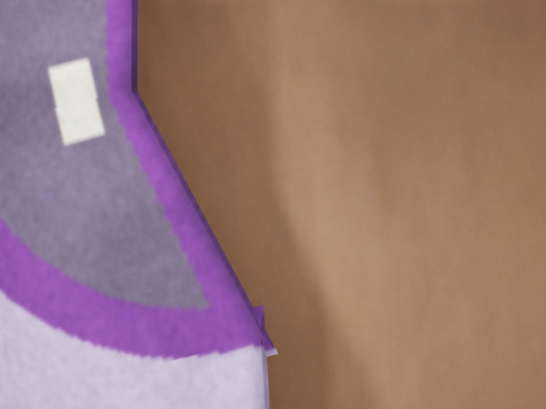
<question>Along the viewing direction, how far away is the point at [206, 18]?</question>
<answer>approx. 26.3 cm</answer>
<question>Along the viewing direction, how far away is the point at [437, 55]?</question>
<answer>approx. 26.0 cm</answer>
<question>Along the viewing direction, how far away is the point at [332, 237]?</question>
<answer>approx. 25.5 cm</answer>
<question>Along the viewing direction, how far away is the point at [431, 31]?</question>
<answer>approx. 26.0 cm</answer>
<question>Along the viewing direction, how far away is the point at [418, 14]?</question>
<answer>approx. 26.1 cm</answer>
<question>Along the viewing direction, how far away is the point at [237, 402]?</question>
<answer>approx. 17.4 cm</answer>
